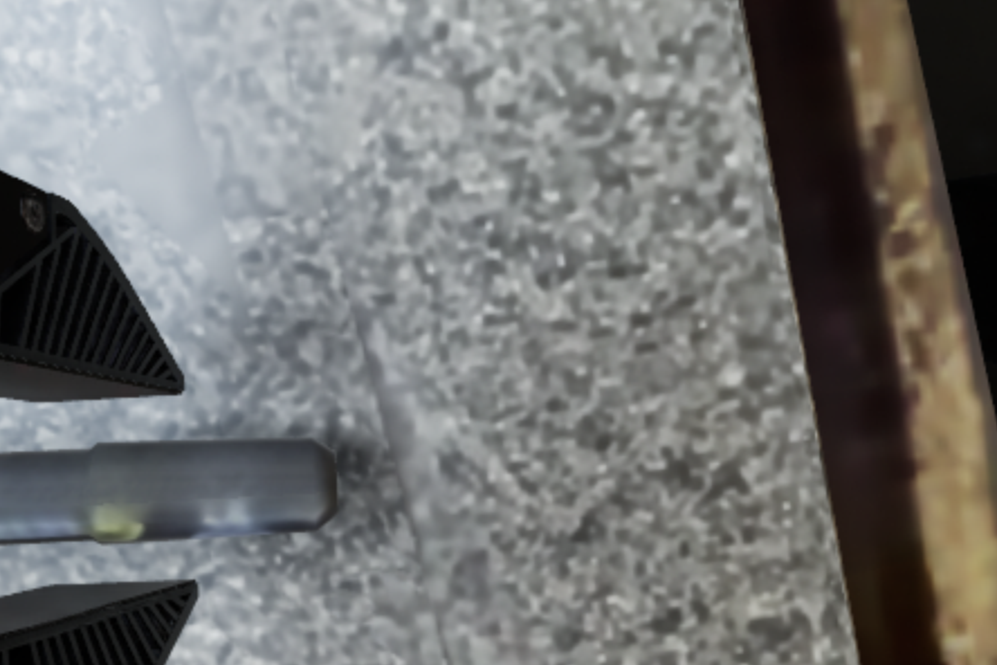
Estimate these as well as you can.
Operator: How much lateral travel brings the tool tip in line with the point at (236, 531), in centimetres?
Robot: 1.8 centimetres right.
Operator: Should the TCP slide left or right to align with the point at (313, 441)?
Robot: Right.
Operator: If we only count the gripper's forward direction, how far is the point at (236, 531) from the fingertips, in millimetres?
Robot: 10 millimetres.
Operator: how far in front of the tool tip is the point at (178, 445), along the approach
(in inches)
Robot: 0.3 inches.
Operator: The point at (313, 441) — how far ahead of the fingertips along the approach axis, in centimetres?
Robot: 1.4 centimetres.
